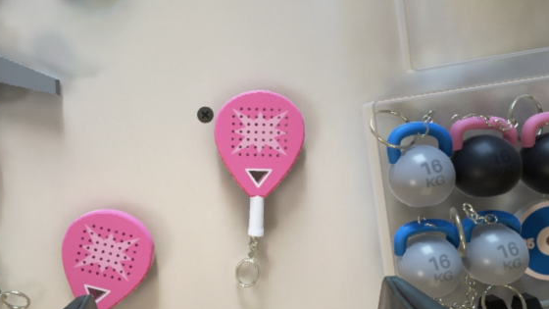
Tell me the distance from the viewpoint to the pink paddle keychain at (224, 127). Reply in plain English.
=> The estimated depth of the pink paddle keychain at (224, 127) from the camera is 20.5 centimetres.
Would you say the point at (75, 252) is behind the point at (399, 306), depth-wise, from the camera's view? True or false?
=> true
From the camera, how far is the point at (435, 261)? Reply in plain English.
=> The range from the camera to the point at (435, 261) is 19.7 centimetres.
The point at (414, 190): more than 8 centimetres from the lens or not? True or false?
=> true
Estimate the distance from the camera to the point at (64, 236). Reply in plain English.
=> From where the picture was taken, the point at (64, 236) is about 19.8 centimetres away.
